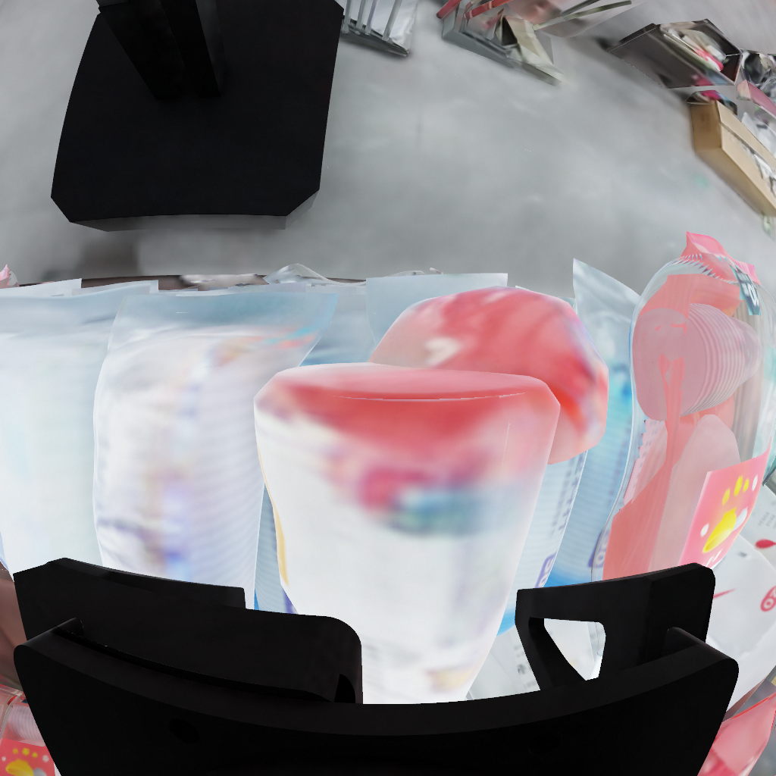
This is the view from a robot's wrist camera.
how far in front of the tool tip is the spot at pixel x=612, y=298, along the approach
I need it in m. Around 0.088 m to go.
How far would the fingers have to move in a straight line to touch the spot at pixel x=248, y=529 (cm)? The gap is 6.1 cm.
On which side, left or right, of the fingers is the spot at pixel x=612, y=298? Right, that's it.
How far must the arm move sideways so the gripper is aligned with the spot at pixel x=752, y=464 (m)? Roughly 0.216 m right.
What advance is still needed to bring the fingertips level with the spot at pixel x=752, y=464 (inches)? 1.1 in forward.
